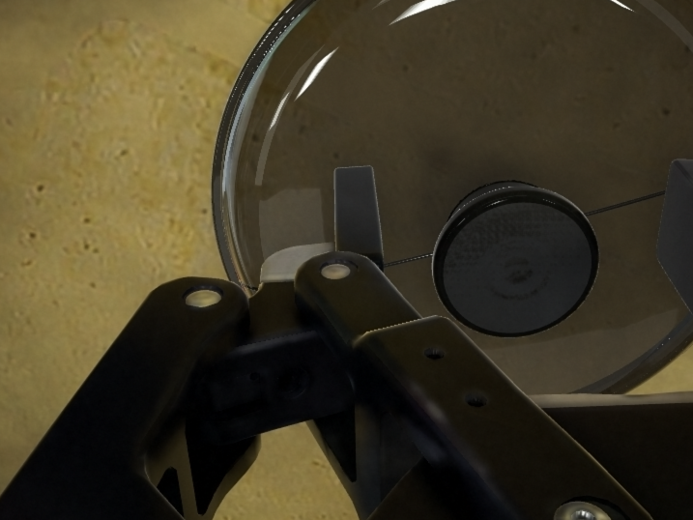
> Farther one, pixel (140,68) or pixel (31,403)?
pixel (31,403)
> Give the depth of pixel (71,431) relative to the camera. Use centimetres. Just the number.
9.3
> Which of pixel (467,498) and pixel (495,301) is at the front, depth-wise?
pixel (467,498)
